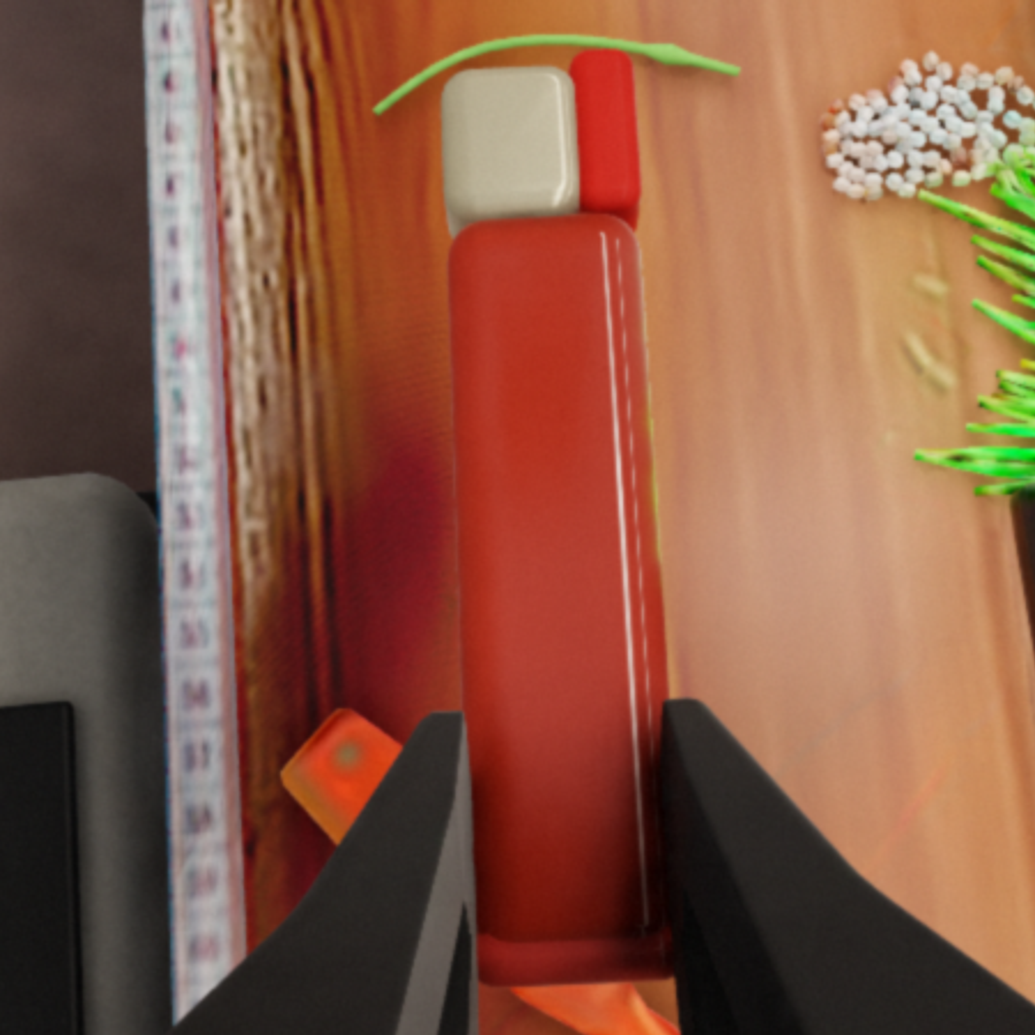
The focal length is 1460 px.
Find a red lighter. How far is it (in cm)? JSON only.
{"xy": [555, 355], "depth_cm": 12.5}
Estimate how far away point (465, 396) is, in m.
0.12
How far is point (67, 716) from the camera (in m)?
0.78
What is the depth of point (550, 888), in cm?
11.5
